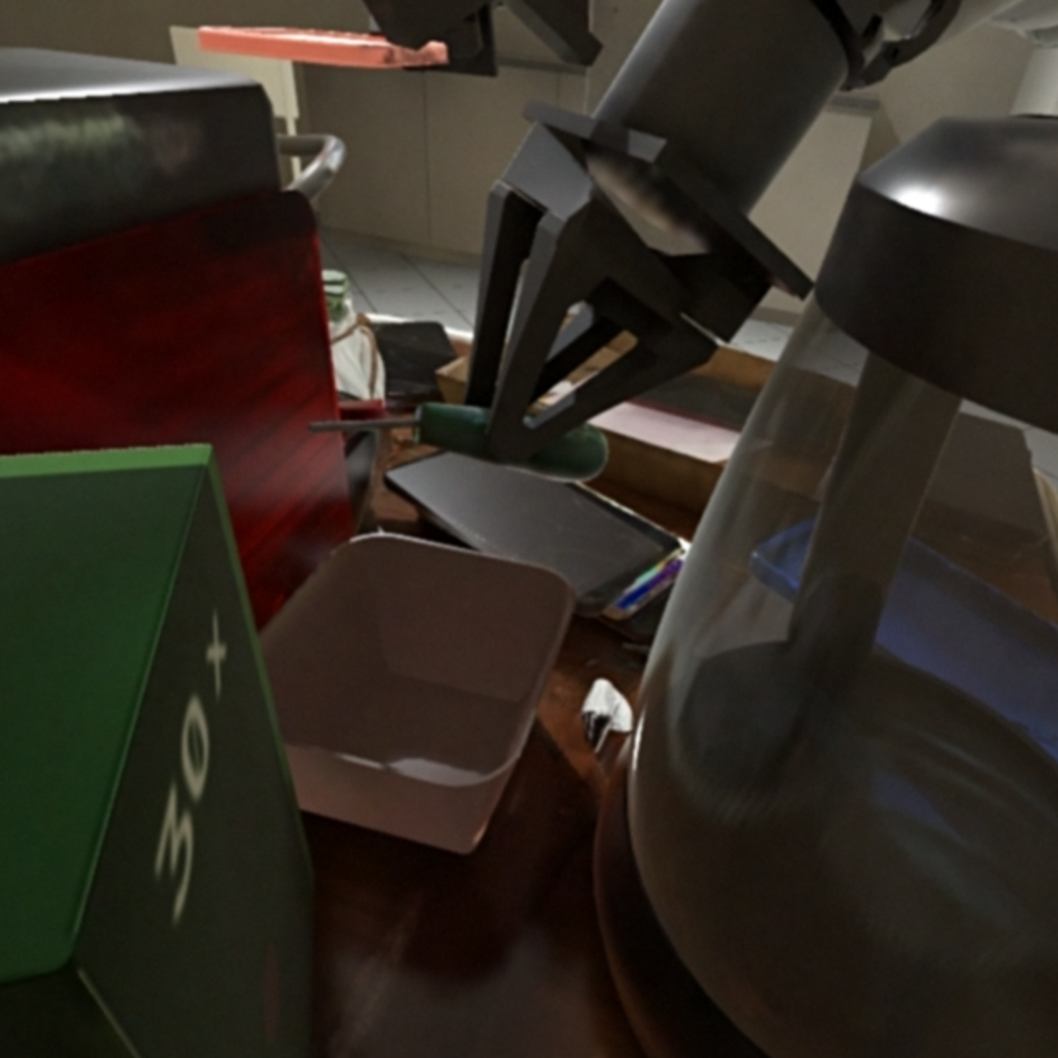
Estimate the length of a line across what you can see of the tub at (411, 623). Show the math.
Real size ≈ 10.4 cm
Opposite edges: (360, 825), (438, 543)
Size in pixels = √((438 - 360)² + (825 - 543)²) = 293 px
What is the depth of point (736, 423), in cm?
50.0
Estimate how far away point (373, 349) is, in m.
0.45
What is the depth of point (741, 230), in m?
0.19
